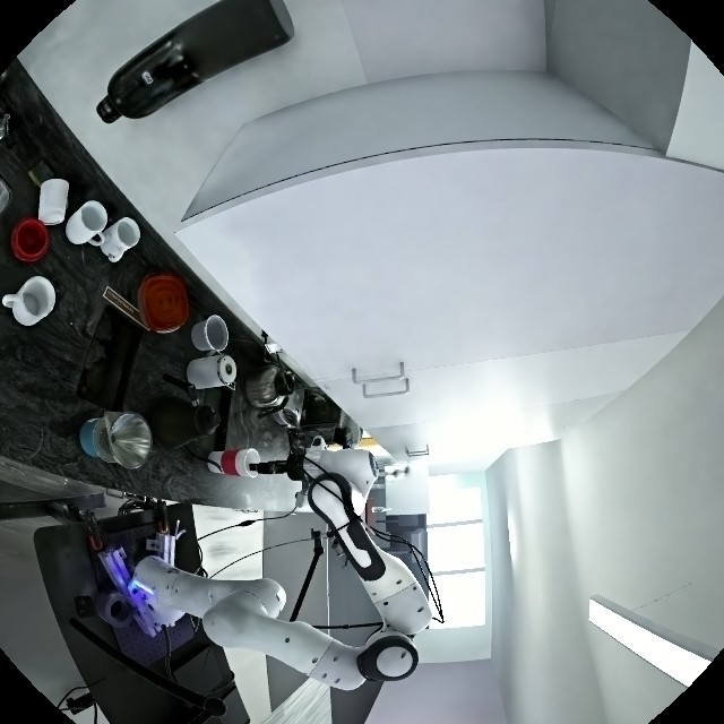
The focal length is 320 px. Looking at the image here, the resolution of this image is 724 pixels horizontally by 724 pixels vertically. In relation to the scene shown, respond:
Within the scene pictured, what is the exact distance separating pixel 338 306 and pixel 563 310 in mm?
374

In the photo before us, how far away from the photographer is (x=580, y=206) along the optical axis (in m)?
0.27

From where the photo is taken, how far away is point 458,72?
0.36 meters

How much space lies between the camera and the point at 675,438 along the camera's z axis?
0.94 metres

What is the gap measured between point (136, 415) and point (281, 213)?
0.49 meters

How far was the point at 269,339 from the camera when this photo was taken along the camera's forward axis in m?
1.18

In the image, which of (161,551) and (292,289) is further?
(161,551)

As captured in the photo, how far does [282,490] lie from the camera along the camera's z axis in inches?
52.62

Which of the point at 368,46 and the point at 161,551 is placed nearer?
the point at 368,46

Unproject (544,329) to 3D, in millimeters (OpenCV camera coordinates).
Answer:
(334, -59, 513)

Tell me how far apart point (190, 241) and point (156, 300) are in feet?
1.72

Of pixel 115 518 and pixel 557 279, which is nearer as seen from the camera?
pixel 557 279

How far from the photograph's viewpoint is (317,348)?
56.3 centimetres

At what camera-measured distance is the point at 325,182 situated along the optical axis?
10.60 inches

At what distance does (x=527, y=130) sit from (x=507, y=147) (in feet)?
0.19

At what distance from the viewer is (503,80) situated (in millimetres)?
320

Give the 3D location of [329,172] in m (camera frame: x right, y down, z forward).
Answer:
(-0.031, -0.181, 0.265)
